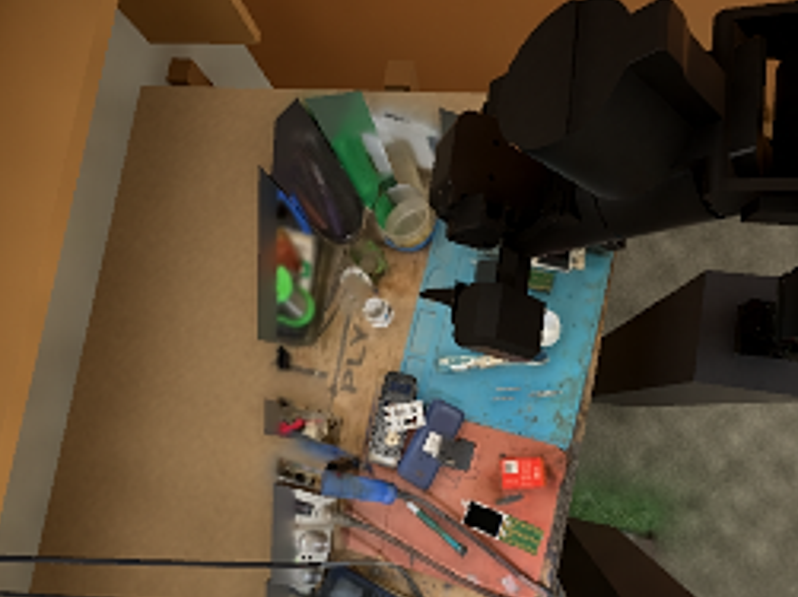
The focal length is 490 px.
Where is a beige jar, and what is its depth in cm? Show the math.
Position in the image: (395, 223)
Opposite edges: (381, 196), (425, 241)
Size in pixels = sqrt((425 - 381)^2 + (241 - 196)^2) = 63 px
Real size: about 8.4 cm
Distance = focal length * real size / size in pixels = 490 * 8.4 / 63 = 65.3 cm
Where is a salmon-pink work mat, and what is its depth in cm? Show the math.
Position in the image: (488, 474)
Opposite edges: (359, 469), (552, 514)
Size in pixels = sqrt((552 - 359)^2 + (514 - 469)^2) = 198 px
Real size: about 24.9 cm
Distance = focal length * real size / size in pixels = 490 * 24.9 / 198 = 61.6 cm
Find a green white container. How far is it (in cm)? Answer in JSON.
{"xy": [338, 109], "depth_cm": 69.1}
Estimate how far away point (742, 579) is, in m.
1.23
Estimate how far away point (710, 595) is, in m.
1.24
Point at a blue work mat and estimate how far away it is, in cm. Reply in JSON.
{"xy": [567, 357], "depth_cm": 61.9}
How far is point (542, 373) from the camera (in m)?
0.62
